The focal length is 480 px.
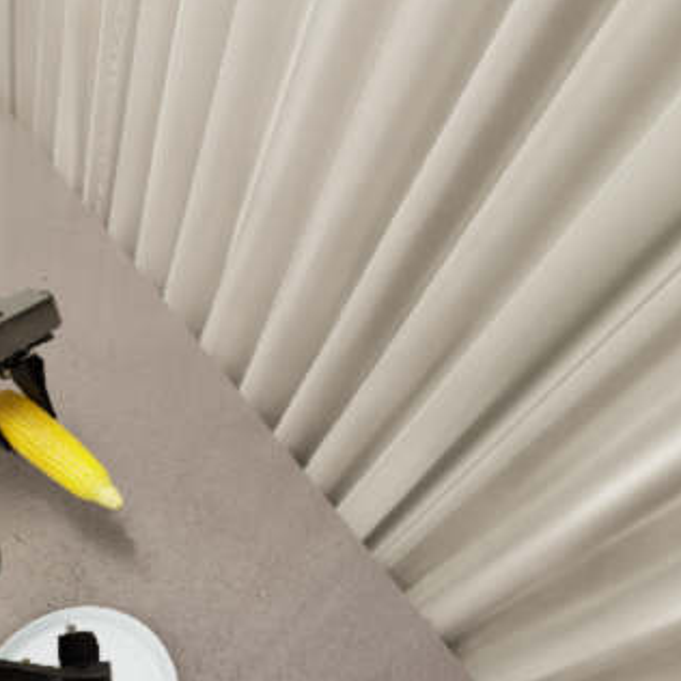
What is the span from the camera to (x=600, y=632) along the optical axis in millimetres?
461

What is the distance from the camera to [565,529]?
0.480 metres

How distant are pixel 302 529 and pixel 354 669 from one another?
0.183 meters

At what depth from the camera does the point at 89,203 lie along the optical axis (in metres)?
1.110

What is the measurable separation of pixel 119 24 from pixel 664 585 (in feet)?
3.777

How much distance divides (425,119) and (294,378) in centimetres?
36.2

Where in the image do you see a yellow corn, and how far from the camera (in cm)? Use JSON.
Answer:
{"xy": [33, 445], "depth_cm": 39.0}

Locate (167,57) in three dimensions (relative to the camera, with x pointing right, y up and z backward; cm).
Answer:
(-31.3, 44.3, -91.2)

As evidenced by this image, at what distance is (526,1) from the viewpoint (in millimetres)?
507

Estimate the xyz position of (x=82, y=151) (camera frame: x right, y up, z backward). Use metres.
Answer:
(-0.610, 0.400, -1.151)

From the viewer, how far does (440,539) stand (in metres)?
0.595

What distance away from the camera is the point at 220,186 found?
81.6cm

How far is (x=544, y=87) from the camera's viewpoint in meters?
0.549

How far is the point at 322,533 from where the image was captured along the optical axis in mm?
611

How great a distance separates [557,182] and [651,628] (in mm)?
403
